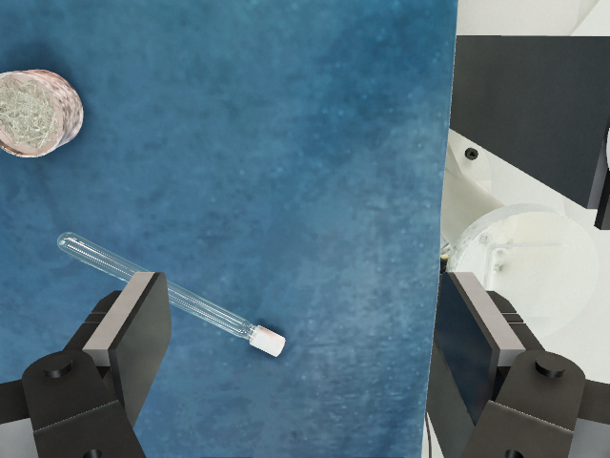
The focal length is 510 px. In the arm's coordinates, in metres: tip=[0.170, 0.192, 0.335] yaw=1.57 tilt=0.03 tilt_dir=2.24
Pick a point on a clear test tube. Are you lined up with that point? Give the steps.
Clear test tube: at (240, 323)
Going straight down, the gripper lands at: (295, 126)
Gap right in the image ≈ -0.051 m
Gap up in the image ≈ -0.172 m
Image right, in the arm's axes = (cos(yaw), sin(yaw)) = (cos(1.57), sin(1.57)) = (0.001, 1.000)
Image up, in the arm's axes = (-sin(yaw), cos(yaw)) = (-1.000, 0.001)
Move = gap right · image right + gap up · image up = -0.051 · (0.001, 1.000) + (-0.172) · (-1.000, 0.001) = (0.172, -0.051) m
New position = tip + move = (0.170, 0.192) + (0.172, -0.051) = (0.342, 0.141) m
Distance to move = √(0.172² + (-0.051)²) = 0.179 m
Lined up (within 0.02 m)? 0.179 ≥ 0.02, so no
